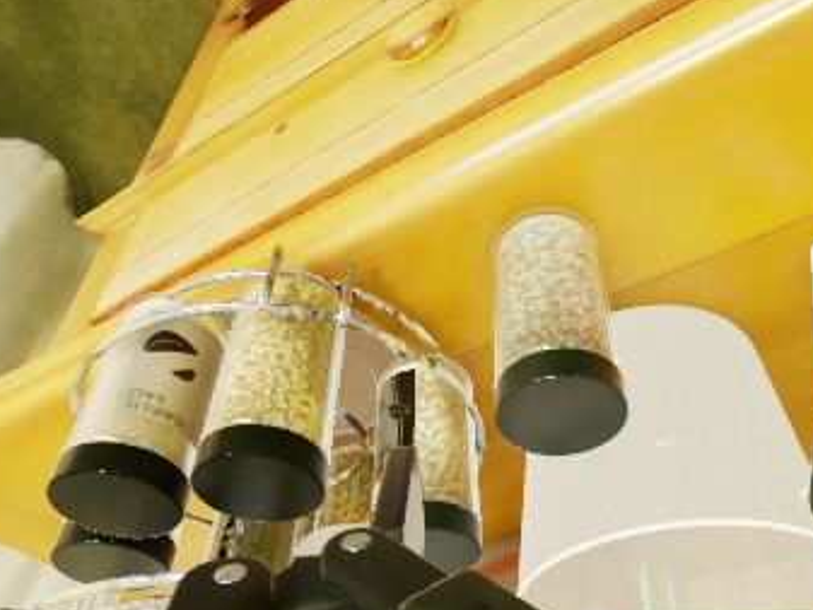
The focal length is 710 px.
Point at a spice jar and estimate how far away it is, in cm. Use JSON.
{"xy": [273, 350], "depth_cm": 24.8}
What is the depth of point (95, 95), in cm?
112.9
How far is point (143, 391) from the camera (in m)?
0.251
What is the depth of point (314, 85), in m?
0.470
